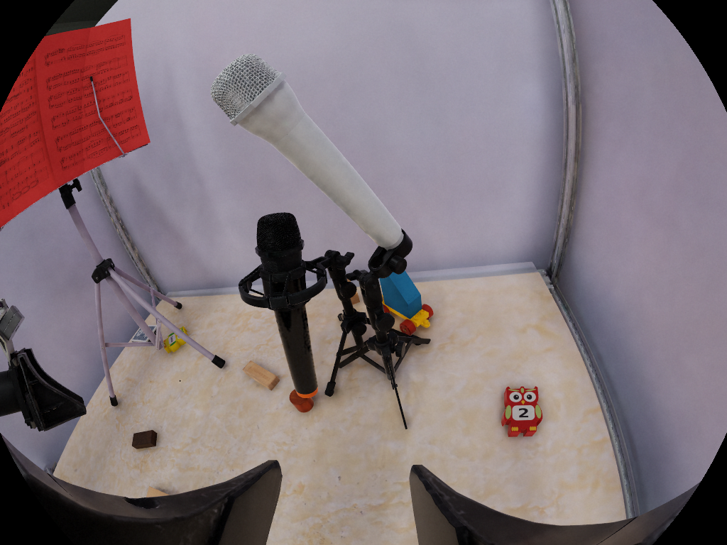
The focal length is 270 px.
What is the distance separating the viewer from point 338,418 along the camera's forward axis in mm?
362

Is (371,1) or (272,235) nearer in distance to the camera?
(272,235)

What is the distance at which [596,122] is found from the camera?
0.283 metres

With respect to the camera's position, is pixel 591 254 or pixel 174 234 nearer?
pixel 591 254

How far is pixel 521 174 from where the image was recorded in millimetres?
445

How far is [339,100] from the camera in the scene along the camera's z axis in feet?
1.360

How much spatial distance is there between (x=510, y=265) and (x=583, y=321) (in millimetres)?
211

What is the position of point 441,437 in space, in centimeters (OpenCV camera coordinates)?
(10.4, 21.9, 30.7)

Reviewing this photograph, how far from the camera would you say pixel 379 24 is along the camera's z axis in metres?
0.322

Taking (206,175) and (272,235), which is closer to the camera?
(272,235)

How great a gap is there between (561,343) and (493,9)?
58.3cm

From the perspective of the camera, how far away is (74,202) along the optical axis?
29.5cm

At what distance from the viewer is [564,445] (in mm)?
240

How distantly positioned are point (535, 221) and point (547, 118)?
22.0 cm

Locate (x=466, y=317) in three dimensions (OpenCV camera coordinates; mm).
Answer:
(188, 82, 470)

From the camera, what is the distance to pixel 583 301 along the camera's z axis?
1.388ft

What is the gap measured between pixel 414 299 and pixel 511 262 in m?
0.286
